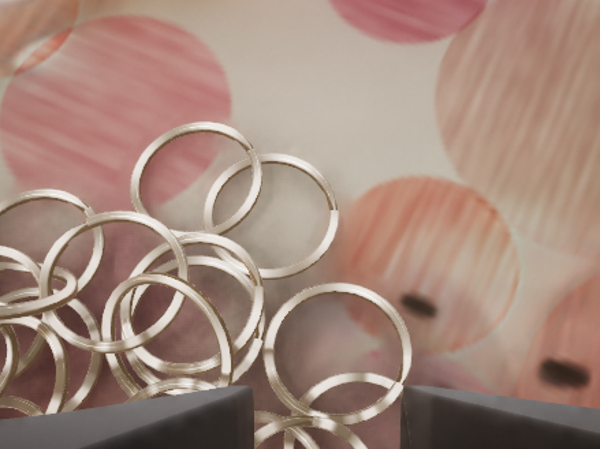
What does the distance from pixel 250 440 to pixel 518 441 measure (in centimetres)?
3.7

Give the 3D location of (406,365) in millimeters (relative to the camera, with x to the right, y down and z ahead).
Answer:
(18, 23, 117)

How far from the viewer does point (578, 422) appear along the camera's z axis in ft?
0.104

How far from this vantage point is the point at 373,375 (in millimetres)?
118

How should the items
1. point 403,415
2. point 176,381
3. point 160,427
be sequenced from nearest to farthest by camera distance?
point 160,427, point 403,415, point 176,381

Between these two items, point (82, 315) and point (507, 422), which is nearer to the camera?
point (507, 422)

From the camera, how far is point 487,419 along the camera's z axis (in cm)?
4.0

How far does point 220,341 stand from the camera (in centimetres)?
10.7

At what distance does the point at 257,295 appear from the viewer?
0.116 m

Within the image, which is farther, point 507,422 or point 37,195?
point 37,195

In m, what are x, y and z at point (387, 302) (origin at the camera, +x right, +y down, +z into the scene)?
(0.015, 0.013, 0.122)

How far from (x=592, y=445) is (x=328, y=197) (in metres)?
0.105

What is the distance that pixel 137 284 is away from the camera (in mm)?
111

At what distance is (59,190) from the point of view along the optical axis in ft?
0.433

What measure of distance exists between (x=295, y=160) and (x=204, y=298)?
3.7cm

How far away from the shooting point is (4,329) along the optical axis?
11.7 cm

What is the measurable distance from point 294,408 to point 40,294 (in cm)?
4.6
